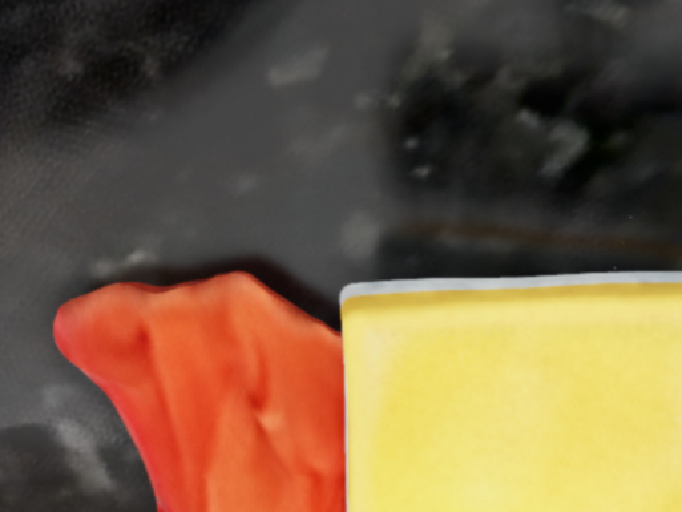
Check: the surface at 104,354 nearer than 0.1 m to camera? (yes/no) No.
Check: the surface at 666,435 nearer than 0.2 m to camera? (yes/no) No.
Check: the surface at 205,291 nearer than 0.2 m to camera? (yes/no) No.
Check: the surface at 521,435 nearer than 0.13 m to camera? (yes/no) No.
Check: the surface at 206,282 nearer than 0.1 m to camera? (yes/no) No.
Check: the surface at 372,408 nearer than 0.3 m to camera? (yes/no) Yes.
